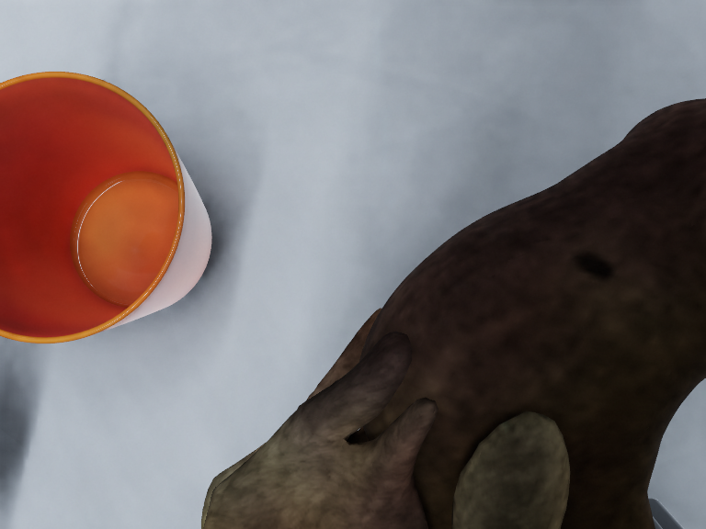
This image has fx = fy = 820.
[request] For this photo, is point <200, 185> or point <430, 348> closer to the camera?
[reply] Point <430, 348>.
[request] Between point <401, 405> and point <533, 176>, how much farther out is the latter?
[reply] 191 millimeters.
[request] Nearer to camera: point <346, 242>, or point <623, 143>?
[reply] Point <623, 143>.
